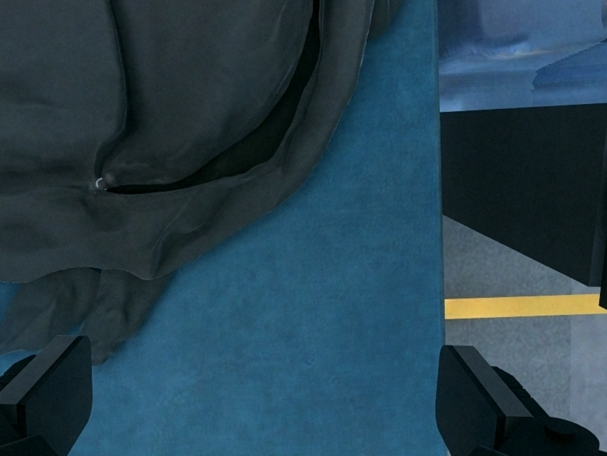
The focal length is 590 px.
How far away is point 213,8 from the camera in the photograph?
363 millimetres

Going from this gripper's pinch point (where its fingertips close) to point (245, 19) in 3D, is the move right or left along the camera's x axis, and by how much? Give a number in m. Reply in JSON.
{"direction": "left", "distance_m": 0.025}

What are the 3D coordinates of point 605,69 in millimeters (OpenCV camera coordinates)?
(425, -223, 845)

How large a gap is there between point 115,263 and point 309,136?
0.158m

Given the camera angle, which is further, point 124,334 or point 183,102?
point 124,334

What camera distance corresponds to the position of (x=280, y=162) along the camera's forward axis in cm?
38.9

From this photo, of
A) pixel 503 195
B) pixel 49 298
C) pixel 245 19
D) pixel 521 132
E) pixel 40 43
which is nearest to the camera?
pixel 245 19

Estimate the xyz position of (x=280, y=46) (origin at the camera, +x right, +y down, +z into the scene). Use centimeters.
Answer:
(-1.4, -10.9, 35.3)

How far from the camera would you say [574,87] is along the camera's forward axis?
870mm

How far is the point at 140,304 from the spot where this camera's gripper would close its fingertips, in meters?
0.298

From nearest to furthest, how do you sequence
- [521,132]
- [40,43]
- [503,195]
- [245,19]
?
[245,19] → [40,43] → [521,132] → [503,195]

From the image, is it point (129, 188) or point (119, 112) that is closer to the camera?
point (119, 112)

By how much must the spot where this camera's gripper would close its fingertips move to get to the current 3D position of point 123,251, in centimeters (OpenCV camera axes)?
(-11.1, -2.0, 23.9)

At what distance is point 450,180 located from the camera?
790mm

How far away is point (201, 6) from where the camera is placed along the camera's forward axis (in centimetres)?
36.8

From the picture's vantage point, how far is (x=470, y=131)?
720 millimetres

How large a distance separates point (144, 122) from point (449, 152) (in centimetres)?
49.7

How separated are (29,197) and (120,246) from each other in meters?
0.074

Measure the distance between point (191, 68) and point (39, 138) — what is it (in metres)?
0.114

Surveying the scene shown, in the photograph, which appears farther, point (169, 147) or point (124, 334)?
point (124, 334)

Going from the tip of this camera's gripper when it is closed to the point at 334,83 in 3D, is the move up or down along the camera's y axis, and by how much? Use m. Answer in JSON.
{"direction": "up", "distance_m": 0.129}

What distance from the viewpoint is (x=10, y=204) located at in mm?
395

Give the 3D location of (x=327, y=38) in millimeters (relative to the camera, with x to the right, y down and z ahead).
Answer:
(16, -123, 384)

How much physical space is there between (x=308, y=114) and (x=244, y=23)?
7.4 cm

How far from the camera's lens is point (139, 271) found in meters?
0.398

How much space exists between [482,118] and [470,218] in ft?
0.389

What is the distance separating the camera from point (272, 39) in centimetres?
34.7
